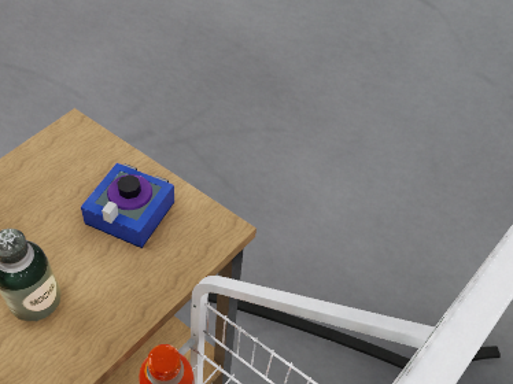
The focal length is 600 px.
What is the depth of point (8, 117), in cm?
234.3
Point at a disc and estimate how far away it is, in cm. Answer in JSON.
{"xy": [124, 187], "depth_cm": 81.1}
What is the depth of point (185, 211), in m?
0.859
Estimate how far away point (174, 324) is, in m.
1.221
